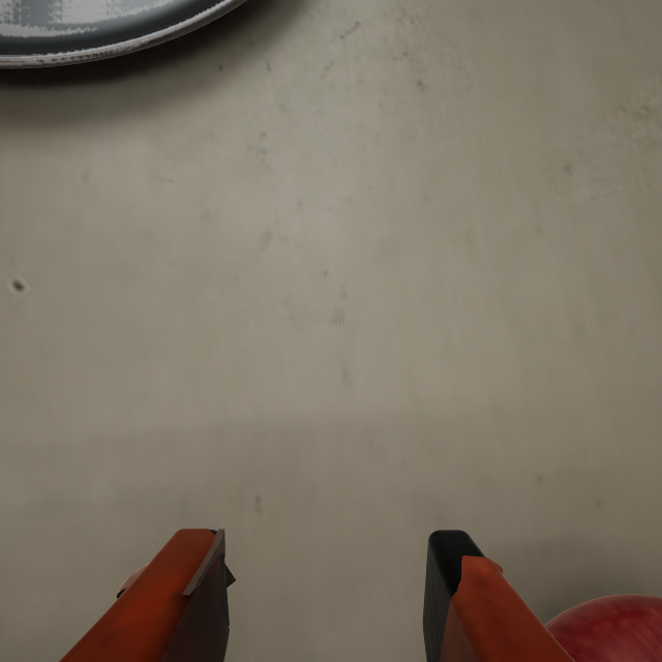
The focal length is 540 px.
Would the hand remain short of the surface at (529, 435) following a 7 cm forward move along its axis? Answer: Yes
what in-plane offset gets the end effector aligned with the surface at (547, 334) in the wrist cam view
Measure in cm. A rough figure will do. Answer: Right by 8 cm, up by 1 cm
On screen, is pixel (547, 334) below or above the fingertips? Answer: Above
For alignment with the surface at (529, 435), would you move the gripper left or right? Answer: Right
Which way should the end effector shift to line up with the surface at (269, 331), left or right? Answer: Left
